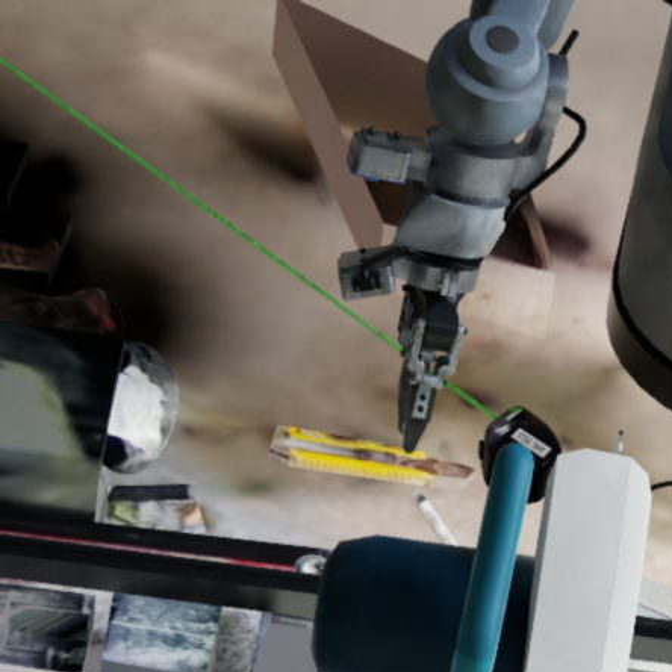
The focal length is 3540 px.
Input: Find the depth of the long yellow block near <362, 454>. (Unit: feet) No need to be exact.
Output: That's 10 ft.
